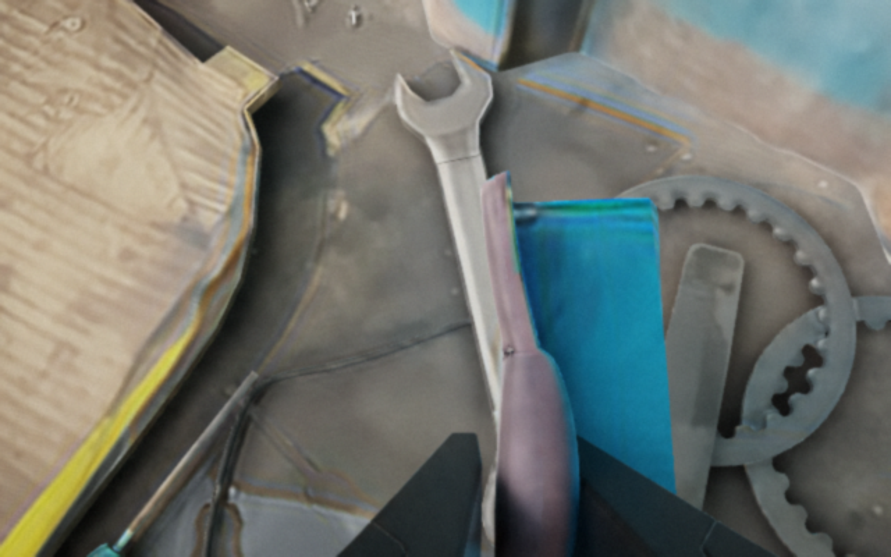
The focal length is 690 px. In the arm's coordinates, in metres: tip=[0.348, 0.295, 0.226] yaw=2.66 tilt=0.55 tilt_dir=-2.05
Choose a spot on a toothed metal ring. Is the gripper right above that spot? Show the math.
Toothed metal ring: pixel (745, 440)
Spot straight below the gripper: (466, 475)
Gap right in the image ≈ 0.106 m
Gap up in the image ≈ 0.013 m
Image right, in the arm's axes = (cos(yaw), sin(yaw)) = (cos(2.66), sin(2.66)) = (-0.886, 0.463)
Image up, in the arm's axes = (-sin(yaw), cos(yaw)) = (-0.463, -0.886)
Move = gap right × image right + gap up × image up = 0.106 × (-0.886, 0.463) + 0.013 × (-0.463, -0.886) = (-0.100, 0.038) m
Target = tip + move = (0.348, 0.295) + (-0.100, 0.038) = (0.248, 0.333) m
Distance to move = √((-0.100)² + 0.038²) = 0.107 m
Lined up (within 0.02 m)? 0.107 ≥ 0.02, so no
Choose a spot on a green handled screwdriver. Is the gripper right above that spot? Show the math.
Green handled screwdriver: pixel (107, 550)
Spot straight below the gripper: (466, 475)
Gap right in the image ≈ -0.128 m
Gap up in the image ≈ -0.026 m
Image right, in the arm's axes = (cos(yaw), sin(yaw)) = (cos(2.66), sin(2.66)) = (-0.886, 0.463)
Image up, in the arm's axes = (-sin(yaw), cos(yaw)) = (-0.463, -0.886)
Move = gap right × image right + gap up × image up = -0.128 × (-0.886, 0.463) + (-0.026) × (-0.463, -0.886) = (0.125, -0.036) m
Target = tip + move = (0.348, 0.295) + (0.125, -0.036) = (0.473, 0.259) m
Distance to move = √(0.125² + (-0.036)²) = 0.130 m
Lined up (within 0.02 m)? 0.130 ≥ 0.02, so no
